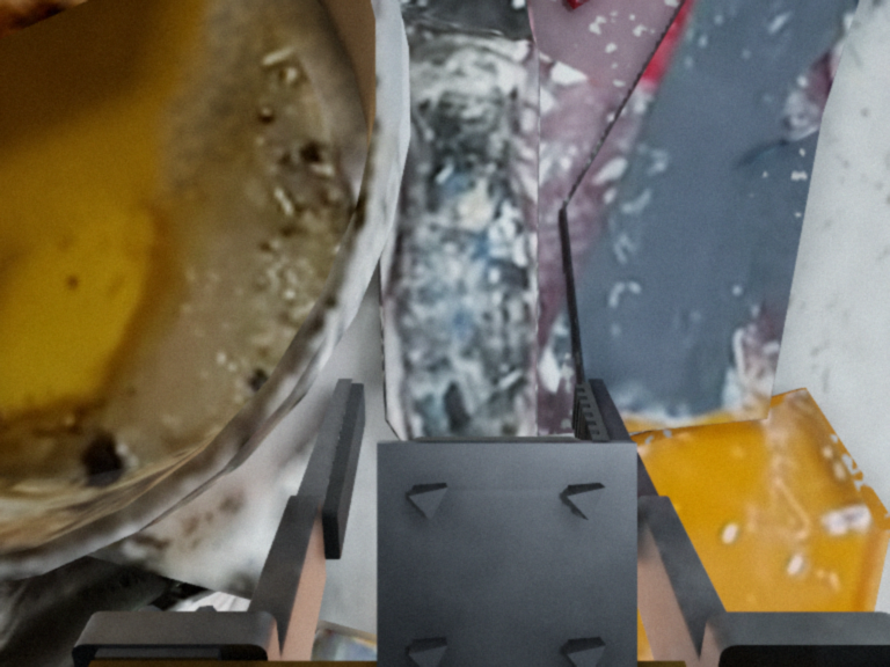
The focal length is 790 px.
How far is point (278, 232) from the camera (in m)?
0.210
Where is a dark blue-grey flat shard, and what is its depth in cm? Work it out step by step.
Location: (663, 177)
Edges: (580, 180), (801, 229)
Span in pixels = sqrt((801 - 580)**2 + (229 - 180)**2) = 226 px
Actual span ~ 6.3 cm
Depth = focal length * actual span / span in pixels = 790 * 6.3 / 226 = 22.0 cm
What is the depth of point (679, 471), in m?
0.217
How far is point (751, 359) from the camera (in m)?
0.215
